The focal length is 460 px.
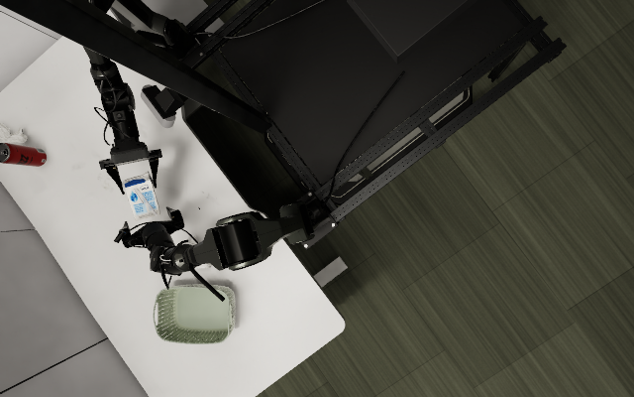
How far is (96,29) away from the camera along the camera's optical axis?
554 mm

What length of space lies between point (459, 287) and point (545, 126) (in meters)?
0.757

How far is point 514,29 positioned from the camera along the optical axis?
1.180 m

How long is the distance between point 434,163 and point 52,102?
142.6cm

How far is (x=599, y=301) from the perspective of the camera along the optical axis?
6.111 ft

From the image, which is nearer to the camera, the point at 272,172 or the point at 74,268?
the point at 74,268

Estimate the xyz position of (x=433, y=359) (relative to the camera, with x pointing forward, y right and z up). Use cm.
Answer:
(195.0, 49.6, -68.6)

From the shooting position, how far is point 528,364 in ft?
6.228

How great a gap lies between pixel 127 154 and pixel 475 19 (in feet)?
3.066

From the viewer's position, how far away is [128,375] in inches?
52.12

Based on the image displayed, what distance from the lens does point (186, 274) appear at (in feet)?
4.328

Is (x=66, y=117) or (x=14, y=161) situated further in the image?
(x=66, y=117)

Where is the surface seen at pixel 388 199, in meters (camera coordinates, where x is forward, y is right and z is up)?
(1.979, 0.311, -0.006)

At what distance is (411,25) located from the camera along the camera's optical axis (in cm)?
115.8

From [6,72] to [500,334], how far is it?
79.66 inches

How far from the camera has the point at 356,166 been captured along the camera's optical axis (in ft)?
4.038

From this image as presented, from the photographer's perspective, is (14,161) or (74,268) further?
(74,268)
